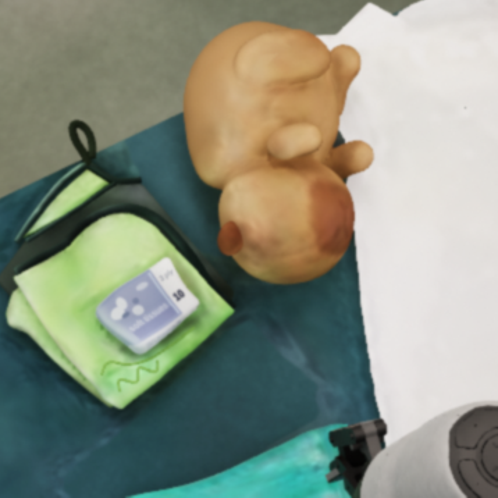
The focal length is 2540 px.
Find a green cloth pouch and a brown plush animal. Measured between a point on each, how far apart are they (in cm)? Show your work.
Green cloth pouch: at (113, 221), depth ≈ 211.1 cm
Brown plush animal: at (270, 212), depth ≈ 202.1 cm
Difference across the image ≈ 12.0 cm
Depth difference = 211.1 - 202.1 = 9.0 cm
Straight-line distance = sqrt(difference across the image^2 + depth difference^2) = sqrt(12.0^2 + 9.0^2) = 15.0 cm
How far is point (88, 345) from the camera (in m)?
2.071
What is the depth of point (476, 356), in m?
2.078
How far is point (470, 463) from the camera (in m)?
1.529
